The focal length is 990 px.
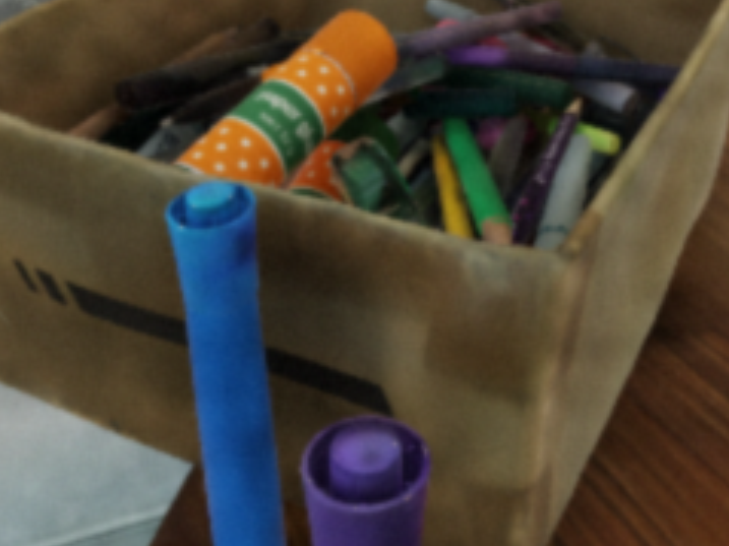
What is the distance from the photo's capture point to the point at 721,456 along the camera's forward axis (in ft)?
0.985

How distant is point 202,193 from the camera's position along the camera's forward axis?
19.7 centimetres

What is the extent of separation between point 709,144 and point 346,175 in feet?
0.439

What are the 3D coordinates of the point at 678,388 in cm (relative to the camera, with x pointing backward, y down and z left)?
(-32.5, 3.8, -10.3)

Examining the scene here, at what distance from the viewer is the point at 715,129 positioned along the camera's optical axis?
1.127ft

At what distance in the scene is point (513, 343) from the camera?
0.212 m

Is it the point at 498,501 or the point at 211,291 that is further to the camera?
the point at 498,501

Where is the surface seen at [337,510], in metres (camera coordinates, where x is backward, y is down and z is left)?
(-0.136, 0.033, 0.004)

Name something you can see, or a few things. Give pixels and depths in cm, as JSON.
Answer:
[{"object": "orange glue stick", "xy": [269, 126], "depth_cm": 29.5}, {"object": "purple pen", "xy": [666, 74], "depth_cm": 36.5}, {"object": "patterned pencil", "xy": [565, 123], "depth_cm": 34.0}, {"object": "blue broad marker", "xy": [233, 385], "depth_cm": 21.6}]

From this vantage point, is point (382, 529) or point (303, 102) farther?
point (303, 102)

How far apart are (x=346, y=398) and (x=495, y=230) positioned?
0.194 ft

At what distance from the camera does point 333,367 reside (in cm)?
24.1

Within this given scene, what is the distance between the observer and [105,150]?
24.0 cm

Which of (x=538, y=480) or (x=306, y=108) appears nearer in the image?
(x=538, y=480)

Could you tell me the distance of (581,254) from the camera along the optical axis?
20.3 centimetres

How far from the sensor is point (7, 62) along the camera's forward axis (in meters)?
0.312

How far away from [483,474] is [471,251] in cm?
6.2

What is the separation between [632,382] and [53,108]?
8.51 inches
